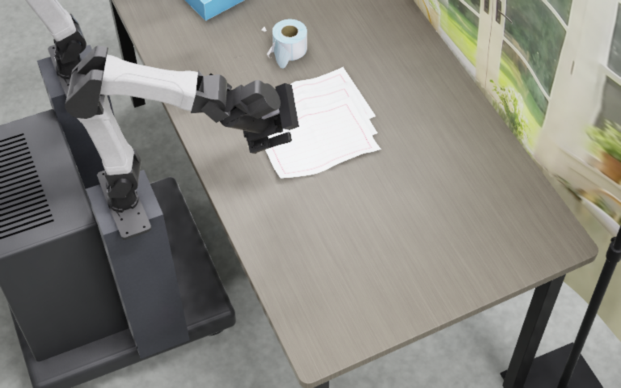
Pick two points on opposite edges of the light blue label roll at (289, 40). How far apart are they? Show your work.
Actual size: about 10.5 cm
Endpoints: (289, 19), (289, 60)
Size in the image = 60 - 19 = 41 px
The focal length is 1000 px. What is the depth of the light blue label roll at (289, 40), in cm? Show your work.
Distance = focal length * actual size / size in the image = 1000 * 10.5 / 41 = 256.1 cm
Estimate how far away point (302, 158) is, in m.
2.349
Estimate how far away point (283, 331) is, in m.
2.086
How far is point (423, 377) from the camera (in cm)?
283.3
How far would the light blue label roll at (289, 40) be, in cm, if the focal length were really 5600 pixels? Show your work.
Distance = focal length * actual size / size in the image = 5600 * 10.5 / 41 = 1434.1 cm
